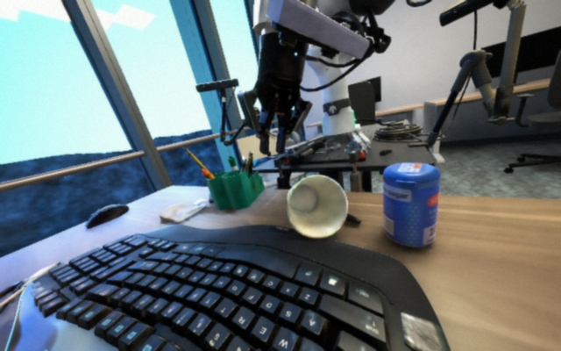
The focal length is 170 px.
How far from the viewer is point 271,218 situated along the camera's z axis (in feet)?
1.138

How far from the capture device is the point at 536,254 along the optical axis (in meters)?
0.177

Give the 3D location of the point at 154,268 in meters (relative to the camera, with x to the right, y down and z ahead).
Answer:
(-0.157, 0.116, 0.211)

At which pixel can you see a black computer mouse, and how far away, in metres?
(107, 211), 0.524 metres

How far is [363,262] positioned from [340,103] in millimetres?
688

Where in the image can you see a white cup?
[316,204]

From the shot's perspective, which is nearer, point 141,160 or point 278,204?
point 278,204

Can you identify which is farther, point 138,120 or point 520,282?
point 138,120

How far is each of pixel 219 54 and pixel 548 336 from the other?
2.105 meters

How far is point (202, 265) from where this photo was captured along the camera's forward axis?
0.203 metres

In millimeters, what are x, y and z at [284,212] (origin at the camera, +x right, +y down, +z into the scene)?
(8, 79, 359)

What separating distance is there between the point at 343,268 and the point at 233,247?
5.62 inches

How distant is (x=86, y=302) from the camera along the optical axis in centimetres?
17.1

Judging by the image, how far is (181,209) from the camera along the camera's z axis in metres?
0.466

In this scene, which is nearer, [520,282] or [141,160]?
[520,282]

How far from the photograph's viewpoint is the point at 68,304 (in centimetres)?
17.2

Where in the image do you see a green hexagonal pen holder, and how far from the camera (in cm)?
(248, 188), 42.3 cm

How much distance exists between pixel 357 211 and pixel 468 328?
0.608 feet

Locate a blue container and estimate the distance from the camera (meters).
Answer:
(421, 206), 0.191 meters

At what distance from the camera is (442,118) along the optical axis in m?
0.496

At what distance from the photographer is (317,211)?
0.319 metres
